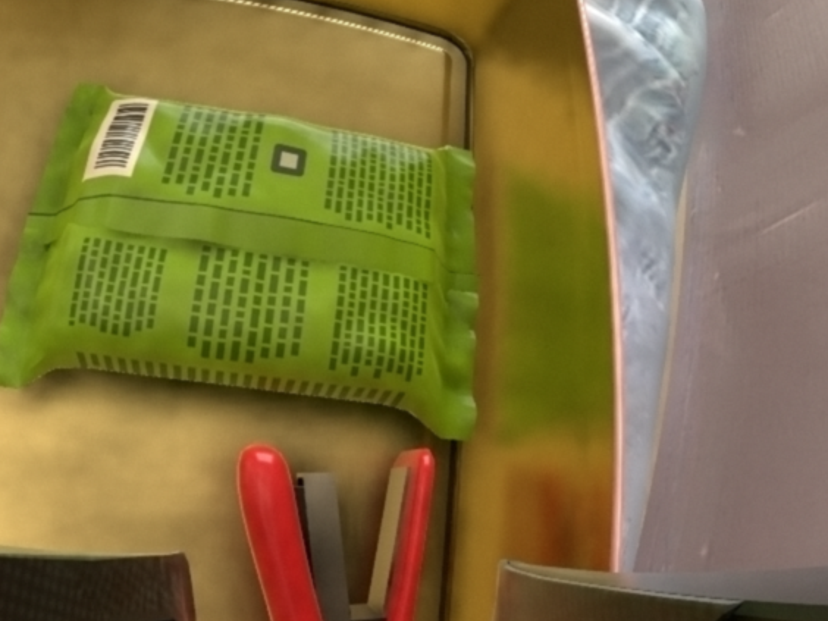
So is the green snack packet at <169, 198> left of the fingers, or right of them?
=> left
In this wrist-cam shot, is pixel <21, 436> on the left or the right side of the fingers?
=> left
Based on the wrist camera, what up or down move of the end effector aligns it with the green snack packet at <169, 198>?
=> 6.8 centimeters up
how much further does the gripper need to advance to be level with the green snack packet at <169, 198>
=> 4.8 centimeters
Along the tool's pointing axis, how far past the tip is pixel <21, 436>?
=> 4.5 centimeters
